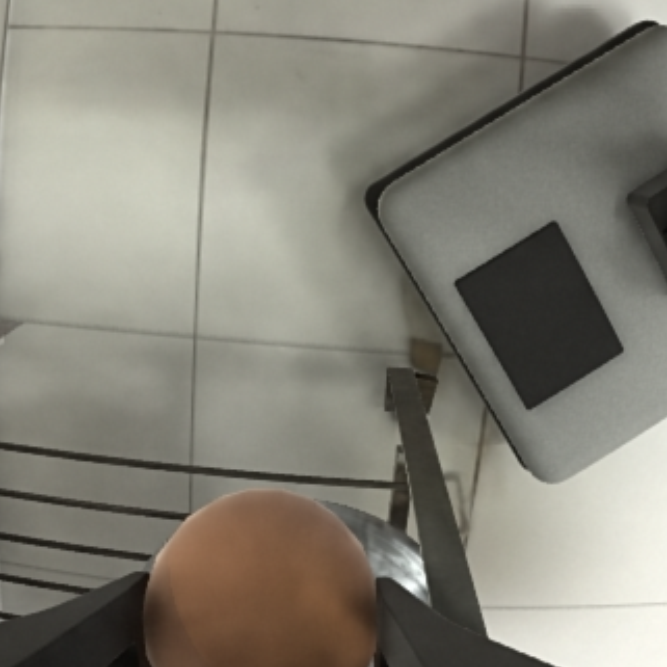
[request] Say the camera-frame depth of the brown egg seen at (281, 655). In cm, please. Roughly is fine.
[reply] 11
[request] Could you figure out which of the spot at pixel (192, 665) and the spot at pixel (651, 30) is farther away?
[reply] spot at pixel (651, 30)
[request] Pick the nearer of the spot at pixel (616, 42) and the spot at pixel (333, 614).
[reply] spot at pixel (333, 614)
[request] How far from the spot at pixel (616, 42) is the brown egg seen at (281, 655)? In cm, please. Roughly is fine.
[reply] 105
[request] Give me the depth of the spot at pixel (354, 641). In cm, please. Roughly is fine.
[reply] 12
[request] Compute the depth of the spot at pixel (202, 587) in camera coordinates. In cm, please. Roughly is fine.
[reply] 12
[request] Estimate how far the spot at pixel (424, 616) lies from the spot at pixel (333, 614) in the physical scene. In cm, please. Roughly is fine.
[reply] 2
